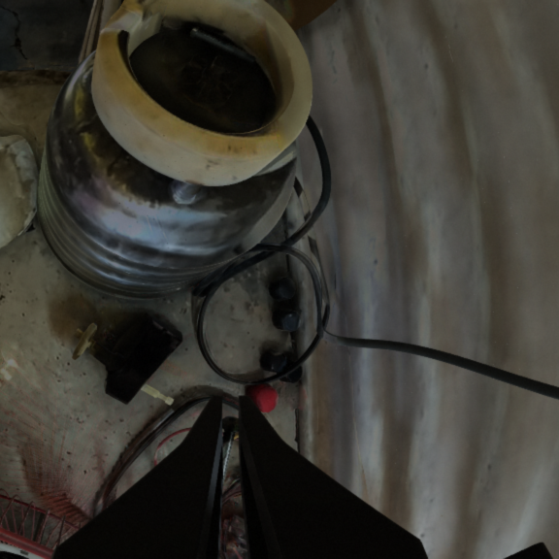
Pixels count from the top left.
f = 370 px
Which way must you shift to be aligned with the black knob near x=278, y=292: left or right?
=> Right, I think.
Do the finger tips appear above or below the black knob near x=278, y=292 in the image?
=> The finger tips appear below the black knob near x=278, y=292 in the image.
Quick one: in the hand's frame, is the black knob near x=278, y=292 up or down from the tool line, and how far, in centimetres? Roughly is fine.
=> It's 6 centimetres down in the gripper's frame.
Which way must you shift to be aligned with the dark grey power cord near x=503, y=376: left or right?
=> Right, I think.
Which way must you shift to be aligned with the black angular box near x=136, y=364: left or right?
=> Left, I think.
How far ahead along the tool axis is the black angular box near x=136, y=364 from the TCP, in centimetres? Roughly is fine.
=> That'd be 13 centimetres.
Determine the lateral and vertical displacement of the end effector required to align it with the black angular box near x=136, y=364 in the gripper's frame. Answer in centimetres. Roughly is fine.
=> Shift 7 centimetres left and 7 centimetres down.
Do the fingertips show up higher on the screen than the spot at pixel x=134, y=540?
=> Yes.
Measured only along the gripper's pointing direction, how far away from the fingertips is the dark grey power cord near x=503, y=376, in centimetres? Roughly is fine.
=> Roughly 3 centimetres.
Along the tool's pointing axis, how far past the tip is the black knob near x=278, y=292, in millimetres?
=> Close to 225 millimetres.
